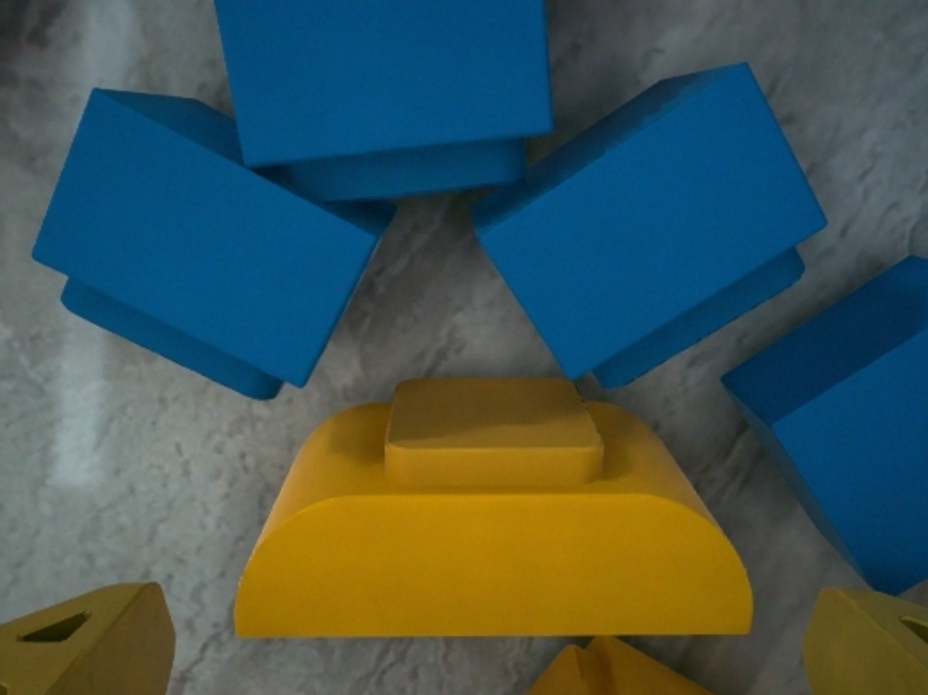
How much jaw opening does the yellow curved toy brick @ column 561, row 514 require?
1.4 in
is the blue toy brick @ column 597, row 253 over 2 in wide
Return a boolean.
False
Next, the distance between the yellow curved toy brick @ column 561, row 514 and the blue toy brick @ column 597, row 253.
1.2 in
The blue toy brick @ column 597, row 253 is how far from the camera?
3.1 in
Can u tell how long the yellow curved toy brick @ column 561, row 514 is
2.1 in
